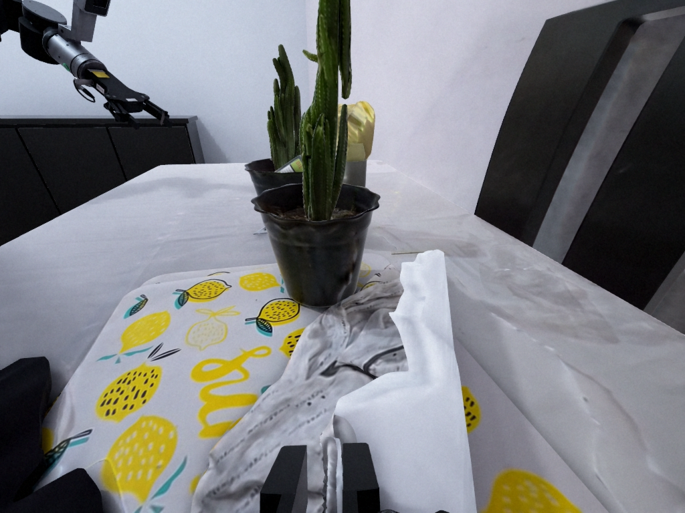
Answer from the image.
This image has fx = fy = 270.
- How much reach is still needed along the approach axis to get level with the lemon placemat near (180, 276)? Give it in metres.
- 0.236 metres
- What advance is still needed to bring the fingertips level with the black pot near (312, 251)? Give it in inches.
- 5.4 inches
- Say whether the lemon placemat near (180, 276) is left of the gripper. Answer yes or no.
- yes
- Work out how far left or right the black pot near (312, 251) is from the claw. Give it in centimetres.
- 2.0 centimetres to the left
